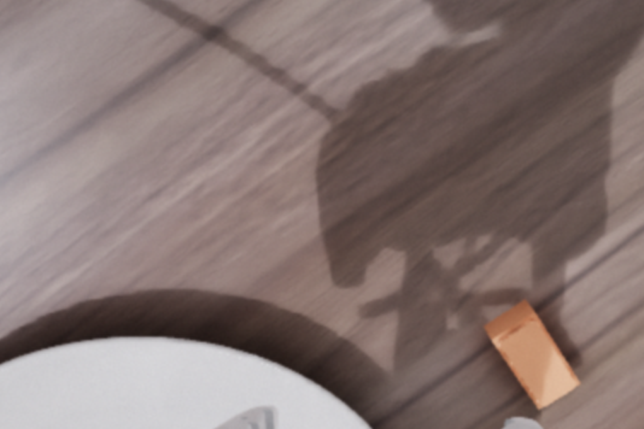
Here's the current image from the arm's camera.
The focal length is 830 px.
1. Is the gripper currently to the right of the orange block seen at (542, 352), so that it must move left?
No
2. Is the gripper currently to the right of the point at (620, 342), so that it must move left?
No
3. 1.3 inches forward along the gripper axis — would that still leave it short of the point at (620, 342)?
Yes
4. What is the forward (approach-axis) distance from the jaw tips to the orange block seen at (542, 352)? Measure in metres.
For the fingertips to be even with the orange block seen at (542, 352), the arm must advance 0.051 metres.
